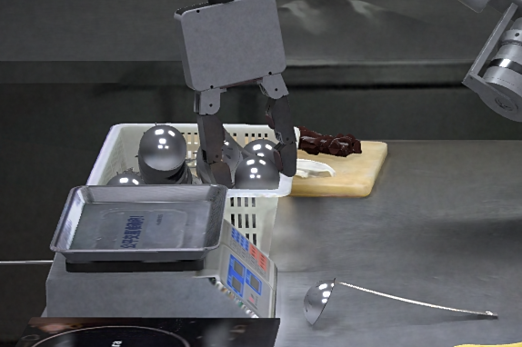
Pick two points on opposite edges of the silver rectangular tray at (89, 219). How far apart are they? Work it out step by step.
True size ≈ 23.8 cm
Edge pixels: (58, 222), (222, 222)
Size in the image = 222 - 58 = 164 px
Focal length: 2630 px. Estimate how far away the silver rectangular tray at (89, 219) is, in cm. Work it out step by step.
Distance = focal length · true size / size in the image = 2630 · 23.8 / 164 = 381.7 cm
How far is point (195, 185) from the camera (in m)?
3.976
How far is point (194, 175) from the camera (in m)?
4.357
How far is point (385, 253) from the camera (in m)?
4.135
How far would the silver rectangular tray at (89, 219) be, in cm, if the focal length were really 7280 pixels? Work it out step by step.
Distance = focal length · true size / size in the image = 7280 · 23.8 / 164 = 1056.5 cm
